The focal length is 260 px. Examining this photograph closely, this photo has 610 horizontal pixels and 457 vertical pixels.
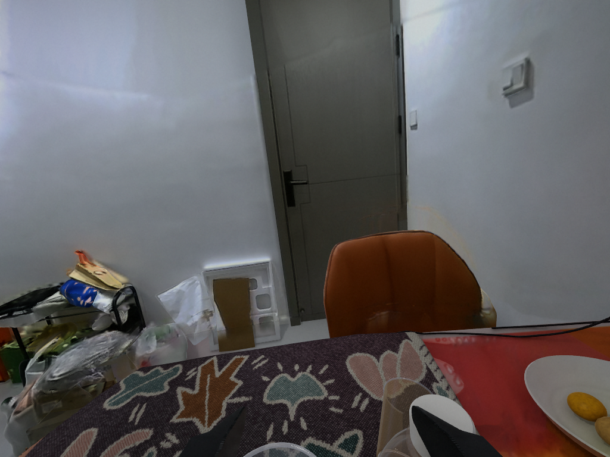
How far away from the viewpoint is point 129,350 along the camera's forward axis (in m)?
1.405

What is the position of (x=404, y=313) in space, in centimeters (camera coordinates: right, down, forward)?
(30.0, 25.7, 79.5)

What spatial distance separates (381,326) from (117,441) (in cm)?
64.3

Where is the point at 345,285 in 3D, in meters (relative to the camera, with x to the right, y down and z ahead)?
(0.118, 0.166, 0.757)

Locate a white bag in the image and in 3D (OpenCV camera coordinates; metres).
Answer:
(192,296), at (-0.659, 0.397, 1.542)

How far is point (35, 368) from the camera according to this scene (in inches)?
50.49

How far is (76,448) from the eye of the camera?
1.288 ft

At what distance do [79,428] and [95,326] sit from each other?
136.4 centimetres

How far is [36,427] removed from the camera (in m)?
0.931

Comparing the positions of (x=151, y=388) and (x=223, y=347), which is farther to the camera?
(x=223, y=347)

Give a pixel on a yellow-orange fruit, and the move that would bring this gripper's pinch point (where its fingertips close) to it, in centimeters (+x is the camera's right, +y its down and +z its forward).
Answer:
(591,410), offset (36.1, 14.7, 20.9)

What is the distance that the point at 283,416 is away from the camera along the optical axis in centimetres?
40.4

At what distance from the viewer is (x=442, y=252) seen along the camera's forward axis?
2.603 feet

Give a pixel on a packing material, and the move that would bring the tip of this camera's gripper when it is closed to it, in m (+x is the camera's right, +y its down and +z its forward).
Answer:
[235,319], offset (-0.449, 0.482, 1.521)

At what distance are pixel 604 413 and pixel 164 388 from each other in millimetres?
666

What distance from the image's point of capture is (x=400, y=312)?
0.794 meters

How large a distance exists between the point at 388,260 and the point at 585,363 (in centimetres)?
46.6

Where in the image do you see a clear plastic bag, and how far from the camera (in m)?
(47, 391), 0.964 m

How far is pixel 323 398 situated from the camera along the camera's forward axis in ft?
1.398

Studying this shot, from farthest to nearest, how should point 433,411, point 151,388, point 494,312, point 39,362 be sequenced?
point 39,362, point 494,312, point 151,388, point 433,411

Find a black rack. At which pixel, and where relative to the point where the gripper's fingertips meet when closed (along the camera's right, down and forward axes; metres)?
[127,328], offset (-1.067, 0.507, 1.431)

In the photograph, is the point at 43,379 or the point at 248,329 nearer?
the point at 43,379
